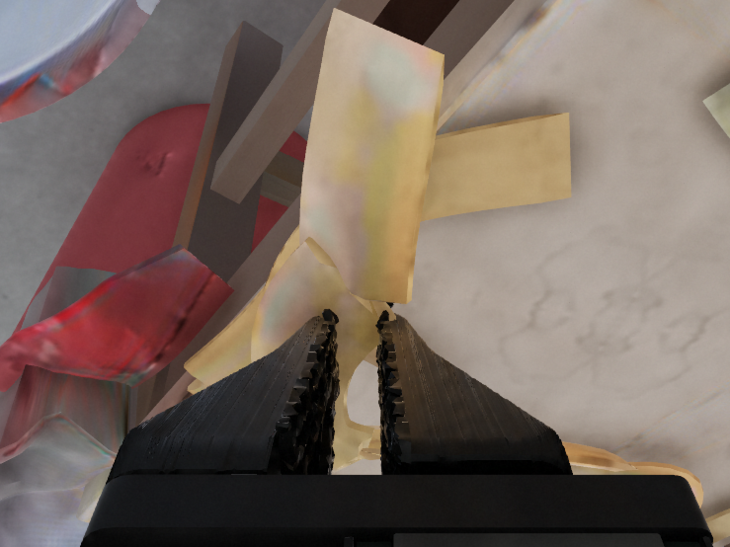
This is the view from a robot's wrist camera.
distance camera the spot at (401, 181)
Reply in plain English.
The spot at (401, 181) appears at a camera distance of 14 centimeters.
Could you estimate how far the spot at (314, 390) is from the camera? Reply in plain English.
The spot at (314, 390) sits 13 centimeters from the camera.
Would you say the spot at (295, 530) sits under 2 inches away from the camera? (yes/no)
No
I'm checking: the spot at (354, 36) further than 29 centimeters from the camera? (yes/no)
No
